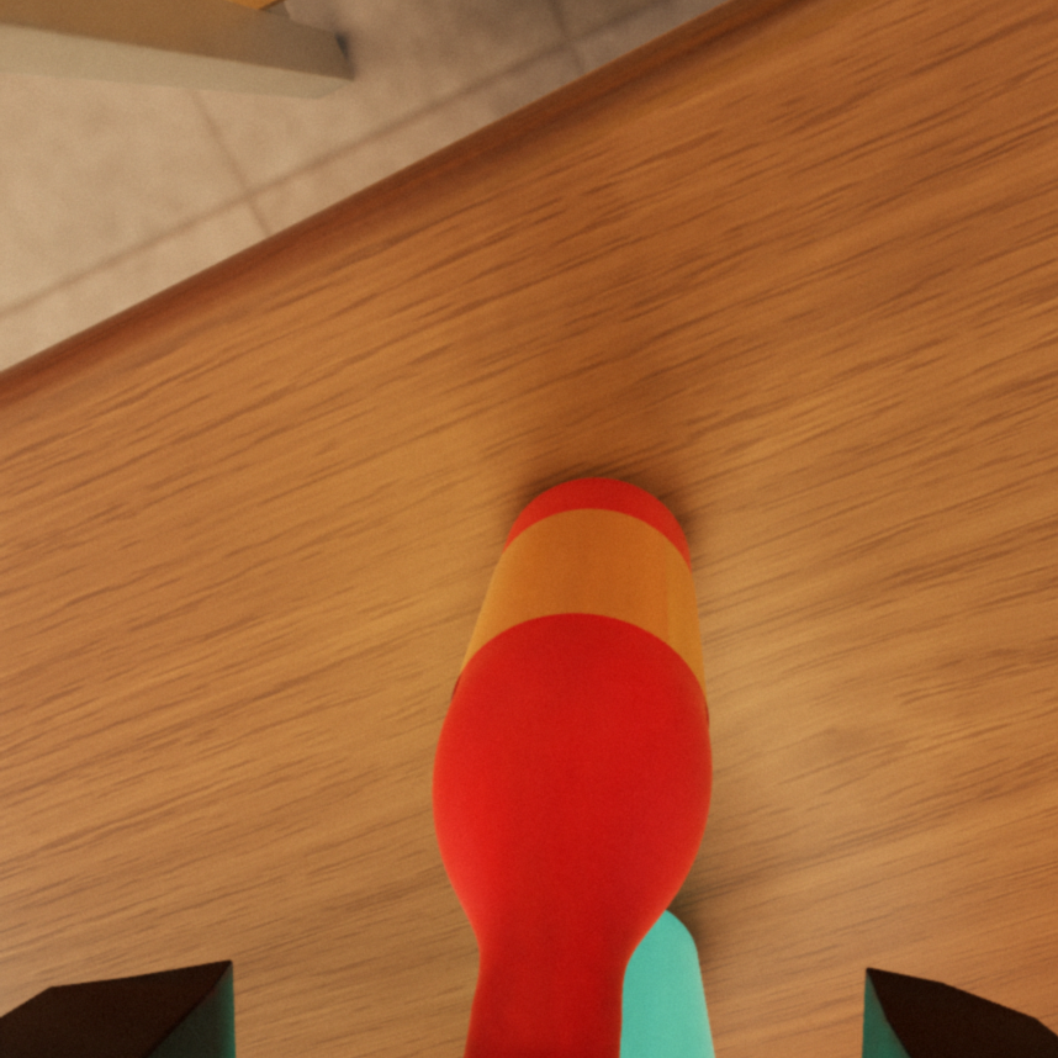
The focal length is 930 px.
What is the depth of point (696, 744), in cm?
10.1
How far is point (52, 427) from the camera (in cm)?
15.4
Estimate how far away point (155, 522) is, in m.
0.161
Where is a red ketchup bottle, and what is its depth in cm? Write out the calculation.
Position in the image: (623, 793)
Opposite edges: (436, 833), (697, 851)
Apparent size = √((697 - 436)² + (851 - 833)²) = 262 px
Real size ≈ 2.7 cm
Depth = focal length × real size / apparent size = 930 × 2.7 / 262 = 9.6 cm
